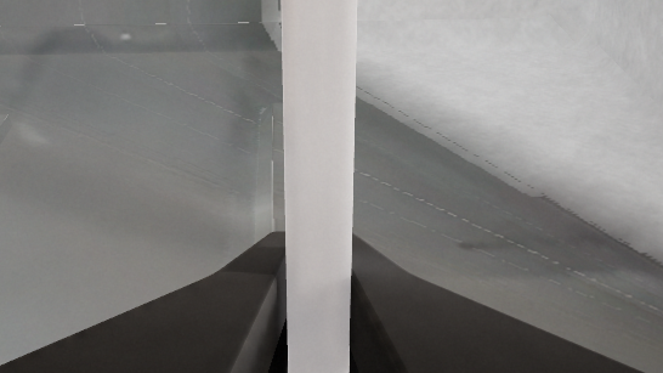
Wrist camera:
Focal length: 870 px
The scene depth at pixel (453,133) is 491 mm.
The depth of pixel (562,294) is 355 mm.
The actual distance between the white strip at (317,44) and pixel (12,261) is close to 320 mm.
The white strip at (317,44) sits 85 mm from the camera.
